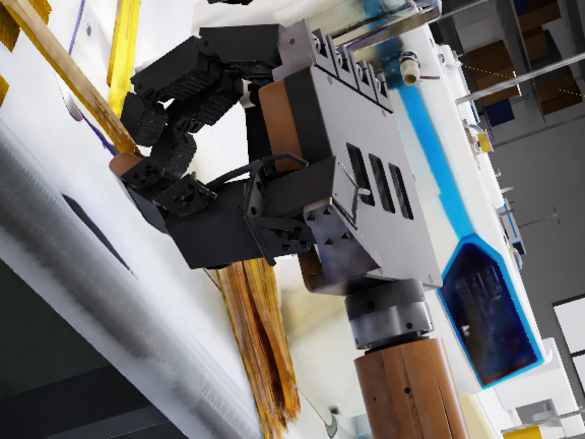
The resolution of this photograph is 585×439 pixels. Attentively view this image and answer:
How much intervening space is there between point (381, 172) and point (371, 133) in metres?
0.024

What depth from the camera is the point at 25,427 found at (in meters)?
1.137

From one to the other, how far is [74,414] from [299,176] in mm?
822

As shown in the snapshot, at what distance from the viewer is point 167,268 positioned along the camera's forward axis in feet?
2.056

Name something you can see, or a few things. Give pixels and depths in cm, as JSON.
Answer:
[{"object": "bundled strips", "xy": [265, 312], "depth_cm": 77.3}, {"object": "white sewing machine plate", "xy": [88, 38], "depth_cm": 62.8}]

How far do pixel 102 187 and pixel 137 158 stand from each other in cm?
11.0

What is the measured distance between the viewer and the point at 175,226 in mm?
405

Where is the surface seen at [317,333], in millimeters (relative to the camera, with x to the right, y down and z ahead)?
(25, 113, 823)

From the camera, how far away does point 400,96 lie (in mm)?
645

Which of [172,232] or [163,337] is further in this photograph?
[163,337]

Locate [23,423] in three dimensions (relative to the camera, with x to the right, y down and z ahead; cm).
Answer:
(-37.2, 28.2, 114.4)

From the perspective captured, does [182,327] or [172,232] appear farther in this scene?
[182,327]

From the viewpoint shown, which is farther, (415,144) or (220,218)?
(415,144)

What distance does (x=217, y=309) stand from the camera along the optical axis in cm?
69.6

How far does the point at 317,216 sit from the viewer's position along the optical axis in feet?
1.248

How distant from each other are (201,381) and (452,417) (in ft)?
0.813

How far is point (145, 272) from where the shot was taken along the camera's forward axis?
0.590m

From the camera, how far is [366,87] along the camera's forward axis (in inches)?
19.98
